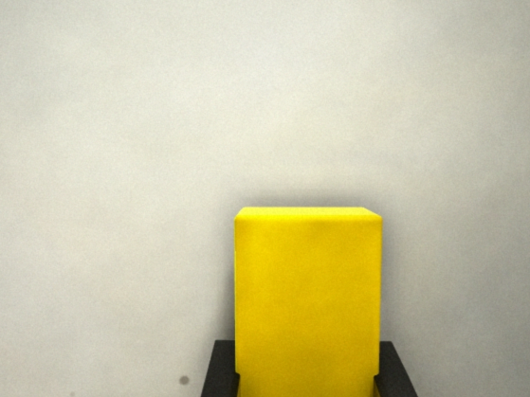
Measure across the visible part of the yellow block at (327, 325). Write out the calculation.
True size ~ 2.7 cm
Opposite edges: (235, 325), (379, 325)
Apparent size = 379 - 235 = 144 px
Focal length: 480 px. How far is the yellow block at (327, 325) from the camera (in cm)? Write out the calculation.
Distance = focal length * true size / apparent size = 480 * 2.7 / 144 = 9.0 cm
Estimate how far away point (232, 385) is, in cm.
8.8
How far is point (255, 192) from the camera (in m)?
0.12
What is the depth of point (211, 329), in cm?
12.2
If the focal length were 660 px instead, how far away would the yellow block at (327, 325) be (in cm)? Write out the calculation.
Distance = focal length * true size / apparent size = 660 * 2.7 / 144 = 12.4 cm
